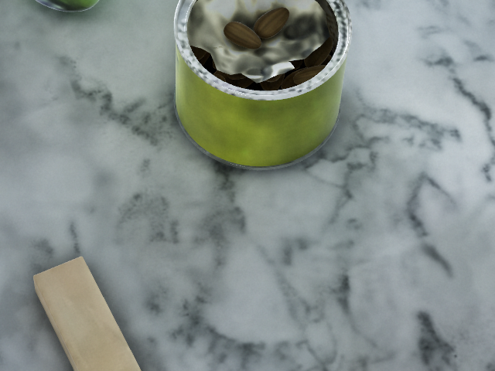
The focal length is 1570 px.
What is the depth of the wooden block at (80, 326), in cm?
71.8
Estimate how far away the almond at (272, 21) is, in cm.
81.9
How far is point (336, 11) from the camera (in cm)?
74.8
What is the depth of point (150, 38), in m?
0.81
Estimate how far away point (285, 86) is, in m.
0.76
